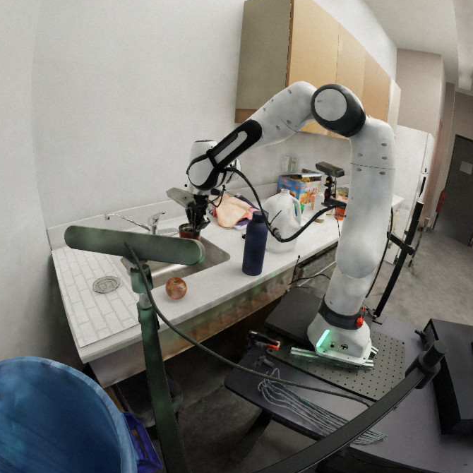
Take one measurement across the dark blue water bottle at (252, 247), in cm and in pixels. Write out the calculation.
Real size ~ 7.0 cm
Endpoints: (244, 246), (265, 249)
Apparent size = sqrt((265 - 244)**2 + (249 - 246)**2) = 21 px
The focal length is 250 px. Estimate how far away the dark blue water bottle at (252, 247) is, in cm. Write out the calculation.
Depth = focal length * real size / apparent size = 250 * 7.0 / 21 = 83.3 cm
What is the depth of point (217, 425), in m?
1.095
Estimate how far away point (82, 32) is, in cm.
59.7
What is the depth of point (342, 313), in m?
0.611
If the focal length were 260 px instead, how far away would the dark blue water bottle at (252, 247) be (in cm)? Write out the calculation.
Depth = focal length * real size / apparent size = 260 * 7.0 / 21 = 86.7 cm
